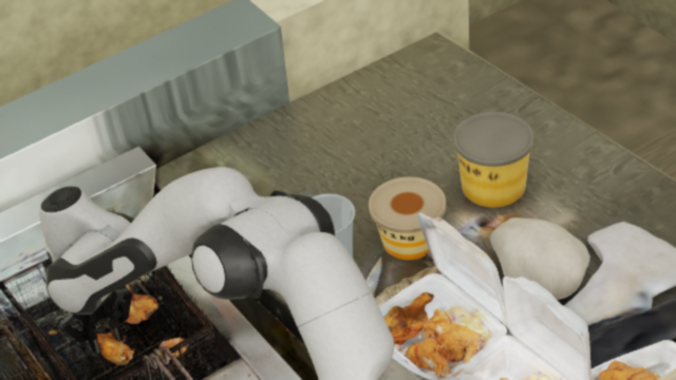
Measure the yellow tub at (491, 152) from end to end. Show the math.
True size ≈ 18.7 cm
Endpoints: (493, 111), (493, 207)
Size in pixels = 207 - 111 = 96 px
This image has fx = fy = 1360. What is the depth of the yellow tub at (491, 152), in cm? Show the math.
Depth = focal length · true size / size in pixels = 1360 · 18.7 / 96 = 264.9 cm
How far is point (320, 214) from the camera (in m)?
1.911
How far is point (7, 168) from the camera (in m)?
2.567
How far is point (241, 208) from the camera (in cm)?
189.9
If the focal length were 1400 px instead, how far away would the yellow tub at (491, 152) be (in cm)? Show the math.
Depth = focal length · true size / size in pixels = 1400 · 18.7 / 96 = 272.7 cm
